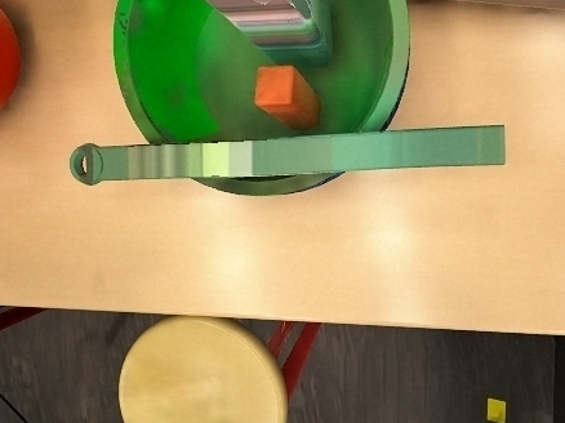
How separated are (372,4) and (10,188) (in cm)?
29.7

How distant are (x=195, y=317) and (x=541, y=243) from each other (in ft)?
1.96

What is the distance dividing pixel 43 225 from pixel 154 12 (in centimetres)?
19.5

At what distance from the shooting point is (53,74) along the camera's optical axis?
0.824 ft

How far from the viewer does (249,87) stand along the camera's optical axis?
0.19 metres

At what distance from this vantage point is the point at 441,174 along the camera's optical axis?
17.6 cm

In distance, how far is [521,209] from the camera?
16.4cm

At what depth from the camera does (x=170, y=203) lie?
24.2 centimetres

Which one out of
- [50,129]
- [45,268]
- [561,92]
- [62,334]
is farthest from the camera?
[62,334]

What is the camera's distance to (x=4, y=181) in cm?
28.3

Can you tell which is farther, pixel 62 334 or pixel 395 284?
pixel 62 334

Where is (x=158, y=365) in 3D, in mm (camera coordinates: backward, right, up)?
(-694, -208, -275)

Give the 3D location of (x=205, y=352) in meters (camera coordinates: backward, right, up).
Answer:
(-0.656, -0.118, -0.247)

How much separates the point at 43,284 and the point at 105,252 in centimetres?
6.0

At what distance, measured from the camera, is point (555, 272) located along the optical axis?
0.545 ft

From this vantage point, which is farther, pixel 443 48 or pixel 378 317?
pixel 378 317

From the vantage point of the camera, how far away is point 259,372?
62.8cm
